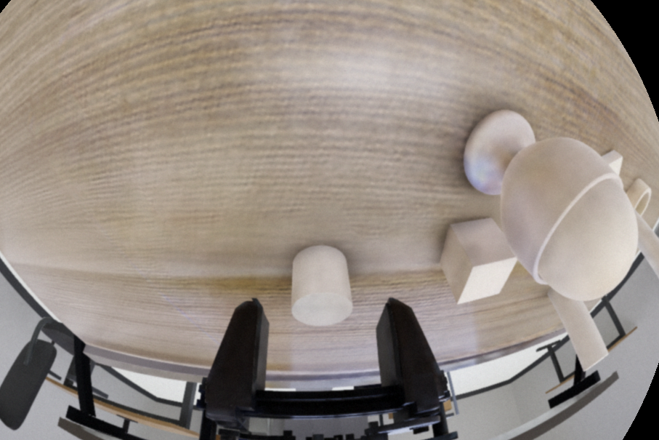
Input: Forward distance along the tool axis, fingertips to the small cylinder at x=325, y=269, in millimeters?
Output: 15 millimeters.
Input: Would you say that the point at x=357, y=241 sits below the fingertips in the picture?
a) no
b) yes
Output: a)
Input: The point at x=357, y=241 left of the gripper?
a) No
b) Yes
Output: a)
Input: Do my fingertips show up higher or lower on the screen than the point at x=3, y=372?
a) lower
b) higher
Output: b)
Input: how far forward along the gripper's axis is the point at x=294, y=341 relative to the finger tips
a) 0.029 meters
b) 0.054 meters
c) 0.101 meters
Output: a)
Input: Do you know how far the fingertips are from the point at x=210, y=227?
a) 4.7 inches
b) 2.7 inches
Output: b)
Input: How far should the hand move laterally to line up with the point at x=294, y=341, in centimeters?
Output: 1.6 centimeters to the left.
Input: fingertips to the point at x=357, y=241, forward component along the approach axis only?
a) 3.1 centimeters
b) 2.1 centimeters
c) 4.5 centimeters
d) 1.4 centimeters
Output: a)
